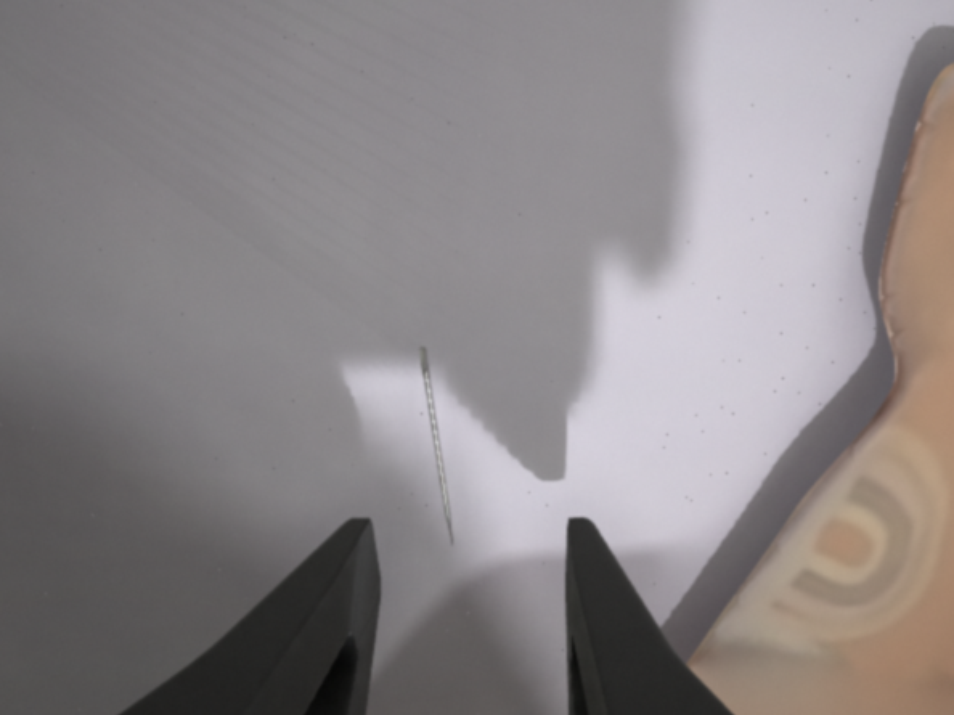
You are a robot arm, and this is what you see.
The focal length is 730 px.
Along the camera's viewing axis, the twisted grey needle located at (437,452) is 10.8 cm out.
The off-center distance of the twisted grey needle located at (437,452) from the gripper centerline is 0.5 cm to the left.
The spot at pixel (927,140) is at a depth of 8.1 cm.
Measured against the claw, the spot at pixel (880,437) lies right.
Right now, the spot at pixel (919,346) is 6.5 cm from the gripper tips.
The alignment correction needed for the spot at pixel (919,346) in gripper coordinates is 5.8 cm to the right and 2.9 cm up.
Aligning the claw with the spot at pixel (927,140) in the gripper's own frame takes 5.2 cm to the right and 5.5 cm up.
